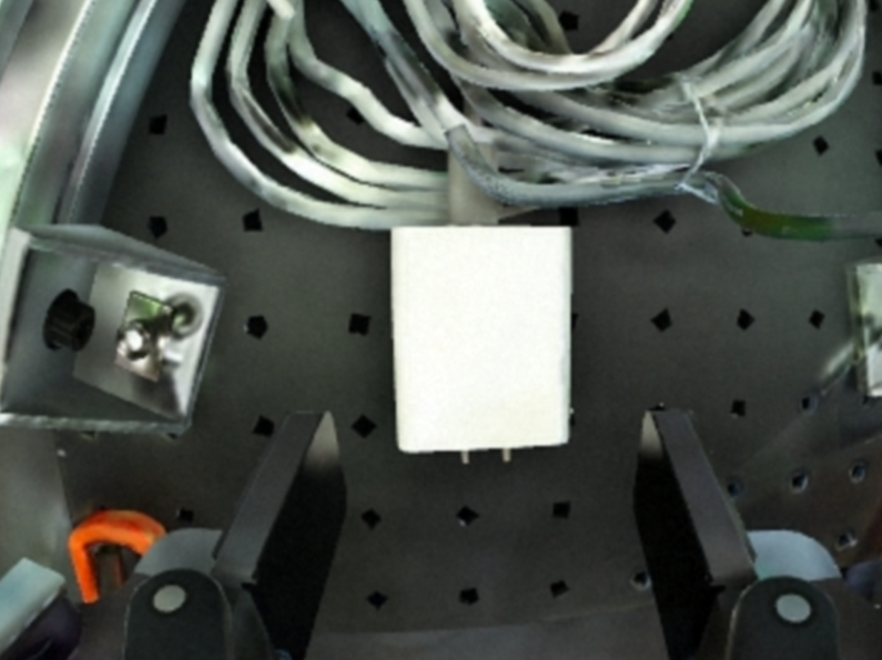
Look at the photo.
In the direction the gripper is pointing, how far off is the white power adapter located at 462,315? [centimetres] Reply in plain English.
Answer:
The approach-axis offset between the TCP and the white power adapter located at 462,315 is 3 cm.
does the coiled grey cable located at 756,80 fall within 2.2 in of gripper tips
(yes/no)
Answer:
no
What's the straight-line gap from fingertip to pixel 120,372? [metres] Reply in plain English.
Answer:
Distance from the claw tips to pixel 120,372 is estimated at 0.09 m.
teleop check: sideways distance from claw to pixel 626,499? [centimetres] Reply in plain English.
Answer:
Taken left-right from the claw, pixel 626,499 is located 4 cm to the right.
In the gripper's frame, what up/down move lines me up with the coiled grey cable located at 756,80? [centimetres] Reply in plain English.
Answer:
The up/down offset of the coiled grey cable located at 756,80 from the tool axis, in the gripper's own frame, is 6 cm up.
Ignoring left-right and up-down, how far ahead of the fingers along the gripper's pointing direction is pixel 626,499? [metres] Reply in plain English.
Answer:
The fingertips would draw even with pixel 626,499 after a forward move of 0.04 m.
